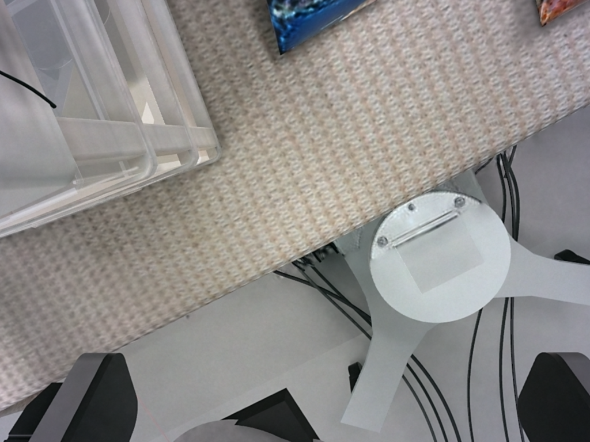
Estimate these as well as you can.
camera-to-point column 282, row 9 distance	248 millimetres
distance from camera to point column 581, row 427	70 millimetres
point column 581, row 427–point column 191, row 103 distance	278 millimetres
deeper of point column 110, row 73 and point column 173, row 106	Point column 173, row 106
measured depth of point column 83, row 358	77 millimetres
point-to-point distance point column 359, row 7–point column 282, row 9	54 millimetres
